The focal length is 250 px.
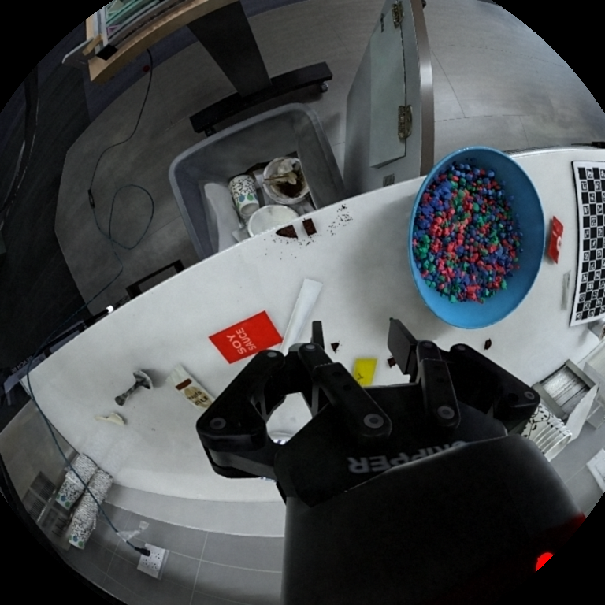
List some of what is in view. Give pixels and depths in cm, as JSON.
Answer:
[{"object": "colored pebbles", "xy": [478, 218], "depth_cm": 19.6}, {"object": "blue bowl", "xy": [519, 282], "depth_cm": 19.8}, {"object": "gravel", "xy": [502, 265], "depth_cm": 20.4}]

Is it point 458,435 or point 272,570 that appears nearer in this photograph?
point 458,435

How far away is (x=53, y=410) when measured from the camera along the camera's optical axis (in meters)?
0.458

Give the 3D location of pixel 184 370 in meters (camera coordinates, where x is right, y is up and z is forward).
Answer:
(-0.170, -0.098, 0.317)

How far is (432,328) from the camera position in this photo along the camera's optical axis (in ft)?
0.922

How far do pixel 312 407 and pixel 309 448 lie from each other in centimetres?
4.1

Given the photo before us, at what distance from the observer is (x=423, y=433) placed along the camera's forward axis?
0.065 meters

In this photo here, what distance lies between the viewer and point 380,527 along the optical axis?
0.026 m

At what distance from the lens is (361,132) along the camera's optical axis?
541 mm

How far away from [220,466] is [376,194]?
251 mm

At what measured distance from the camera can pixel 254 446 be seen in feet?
0.222

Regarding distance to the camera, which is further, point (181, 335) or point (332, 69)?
point (332, 69)

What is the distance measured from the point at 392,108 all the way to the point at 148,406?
26.37 inches

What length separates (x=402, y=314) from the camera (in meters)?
0.275

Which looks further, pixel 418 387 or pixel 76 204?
pixel 76 204

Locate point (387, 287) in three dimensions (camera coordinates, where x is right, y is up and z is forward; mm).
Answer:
(95, 17, 263)

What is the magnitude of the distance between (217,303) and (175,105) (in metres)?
1.247

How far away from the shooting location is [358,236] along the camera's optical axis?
24.3cm
